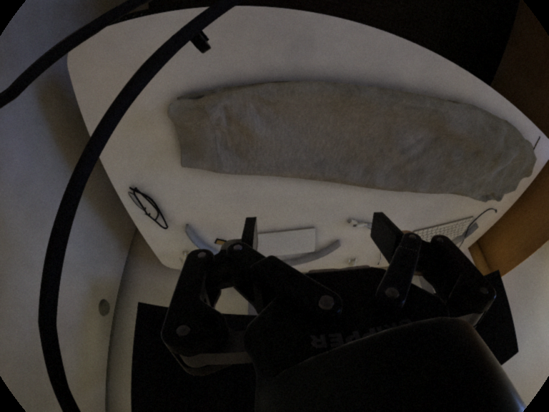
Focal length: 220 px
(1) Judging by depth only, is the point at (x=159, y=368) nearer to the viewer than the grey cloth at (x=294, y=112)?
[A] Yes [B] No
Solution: B
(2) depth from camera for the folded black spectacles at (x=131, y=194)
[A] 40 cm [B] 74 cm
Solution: A
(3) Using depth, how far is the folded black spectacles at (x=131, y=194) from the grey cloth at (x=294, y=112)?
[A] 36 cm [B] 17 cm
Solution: A
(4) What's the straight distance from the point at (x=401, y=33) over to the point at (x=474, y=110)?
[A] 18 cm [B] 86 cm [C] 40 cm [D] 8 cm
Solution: B
